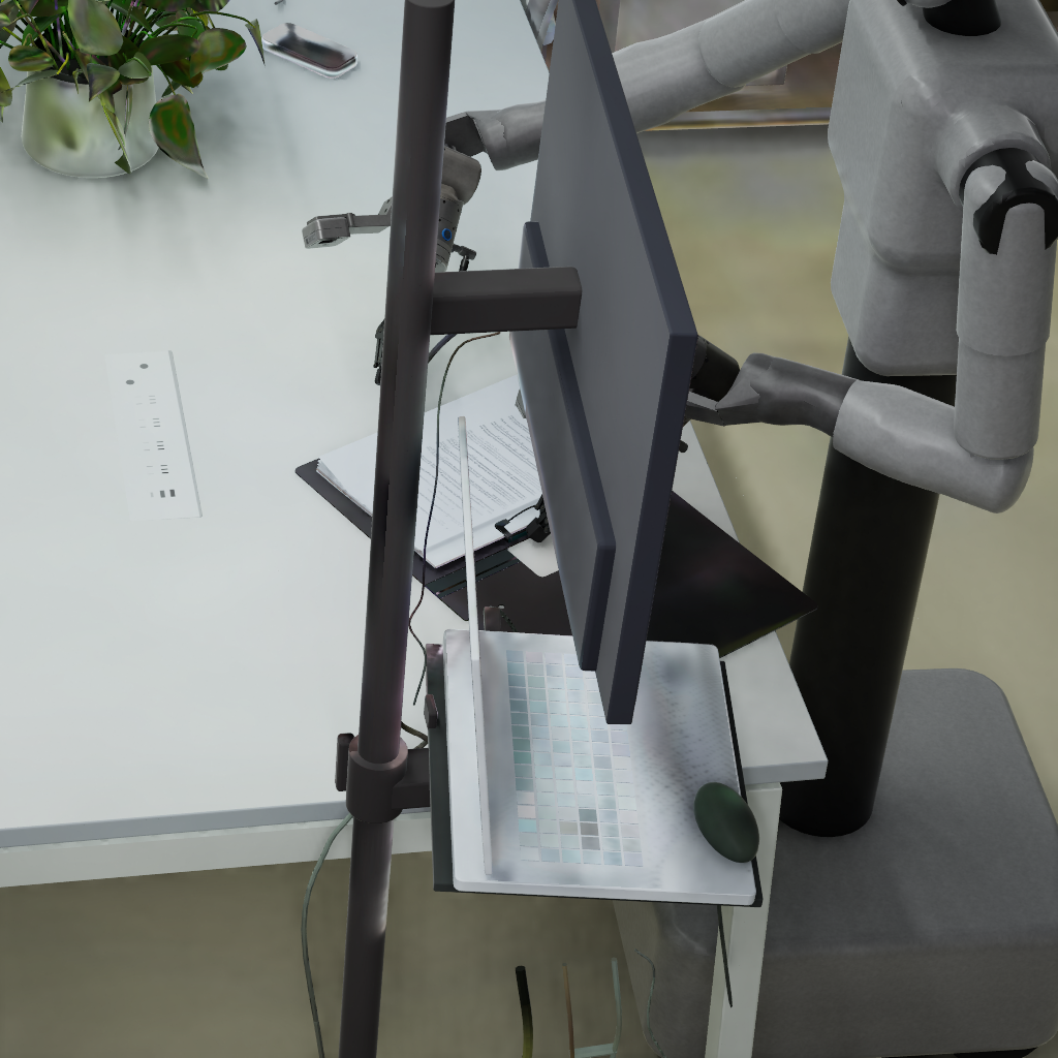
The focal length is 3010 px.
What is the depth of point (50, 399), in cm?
335.1
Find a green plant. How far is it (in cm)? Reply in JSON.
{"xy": [119, 113], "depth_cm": 366.8}
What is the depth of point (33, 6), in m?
3.63
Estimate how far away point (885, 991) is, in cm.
350.6
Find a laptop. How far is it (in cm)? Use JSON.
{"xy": [571, 794], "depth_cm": 272.2}
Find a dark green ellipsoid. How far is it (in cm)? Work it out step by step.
Position in the image: (720, 816)
Edge pixels: (703, 836), (749, 809)
Span in pixels = √((749 − 703)² + (836 − 809)²) = 53 px
Real span ≈ 4.9 cm
Depth = focal length × real span / span in pixels = 3010 × 4.9 / 53 = 278.3 cm
